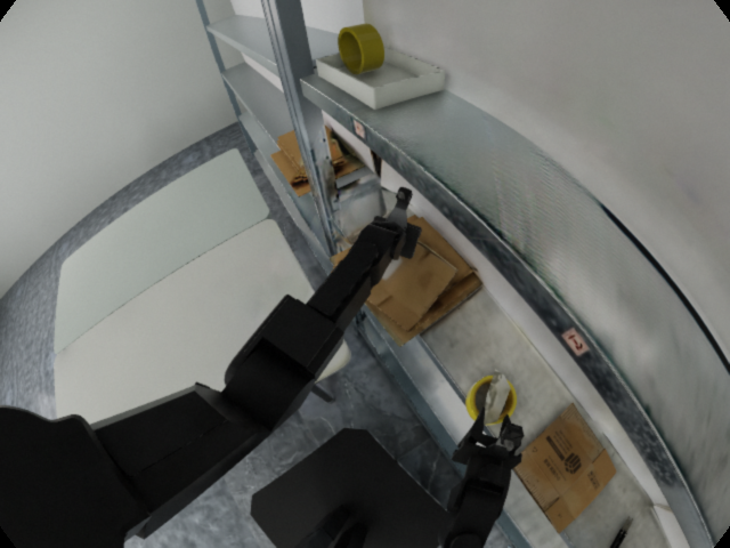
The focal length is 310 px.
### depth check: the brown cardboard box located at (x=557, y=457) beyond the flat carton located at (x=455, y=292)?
No

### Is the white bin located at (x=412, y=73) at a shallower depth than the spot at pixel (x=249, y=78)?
Yes

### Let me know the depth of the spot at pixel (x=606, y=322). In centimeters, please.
~20.4 centimetres

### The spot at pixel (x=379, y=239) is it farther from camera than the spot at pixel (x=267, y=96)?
No

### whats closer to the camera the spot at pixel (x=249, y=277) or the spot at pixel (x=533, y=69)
The spot at pixel (x=533, y=69)

